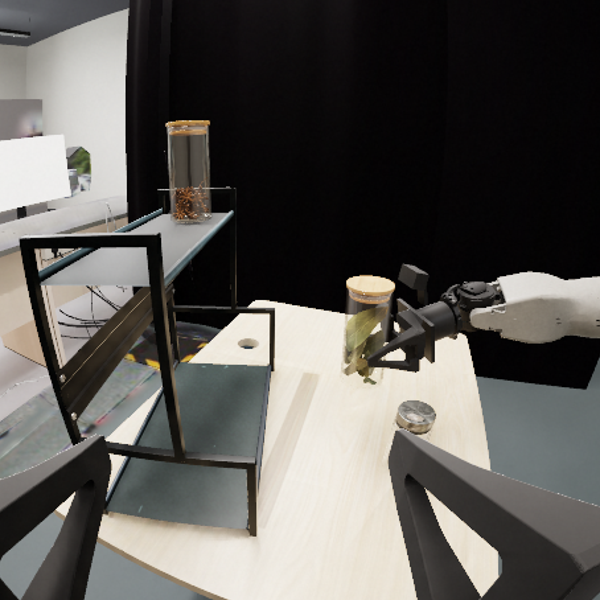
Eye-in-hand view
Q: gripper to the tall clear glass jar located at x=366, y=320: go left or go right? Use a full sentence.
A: The side of the gripper that the tall clear glass jar located at x=366, y=320 is on is the right.
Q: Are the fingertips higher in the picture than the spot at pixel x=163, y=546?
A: Yes.
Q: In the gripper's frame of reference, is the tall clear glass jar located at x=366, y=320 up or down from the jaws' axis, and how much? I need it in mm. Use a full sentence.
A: In gripper coordinates, the vertical correction needed to align with the tall clear glass jar located at x=366, y=320 is 116mm down.
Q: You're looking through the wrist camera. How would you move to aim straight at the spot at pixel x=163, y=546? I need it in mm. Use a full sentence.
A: To face the spot at pixel x=163, y=546 head-on, the hand should translate 115mm left and 334mm down.
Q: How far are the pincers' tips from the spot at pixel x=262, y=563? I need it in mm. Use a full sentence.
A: The gap between the jaw tips and the spot at pixel x=262, y=563 is about 374mm.
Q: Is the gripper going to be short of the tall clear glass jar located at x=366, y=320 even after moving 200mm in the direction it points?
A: yes
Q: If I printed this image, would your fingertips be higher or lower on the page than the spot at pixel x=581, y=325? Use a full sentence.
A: In the image, the fingertips appear lower than the spot at pixel x=581, y=325.
